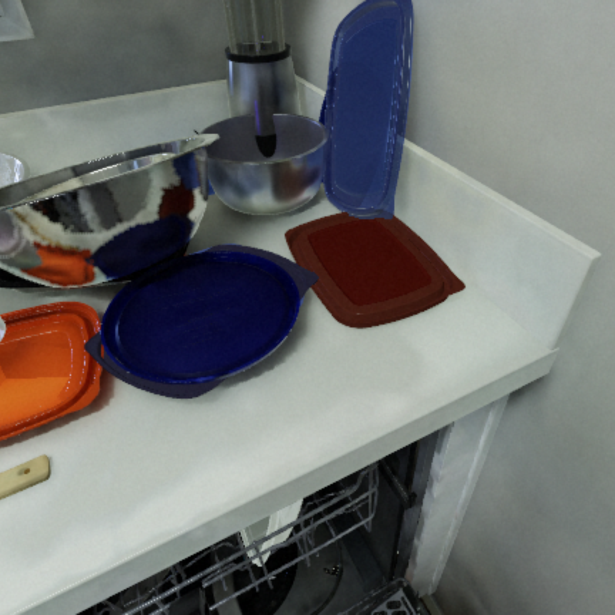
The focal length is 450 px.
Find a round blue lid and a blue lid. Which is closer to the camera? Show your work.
Round blue lid: at (157, 342), depth: about 41.3 cm
Blue lid: at (377, 113), depth: about 52.7 cm
Depths: 41.3 < 52.7
Closer to the camera: round blue lid
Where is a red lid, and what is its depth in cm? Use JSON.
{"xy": [352, 261], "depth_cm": 53.0}
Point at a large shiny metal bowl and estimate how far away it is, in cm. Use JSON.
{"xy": [141, 208], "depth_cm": 39.8}
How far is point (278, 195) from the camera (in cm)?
59.2
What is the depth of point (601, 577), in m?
0.492
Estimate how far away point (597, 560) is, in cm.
48.9
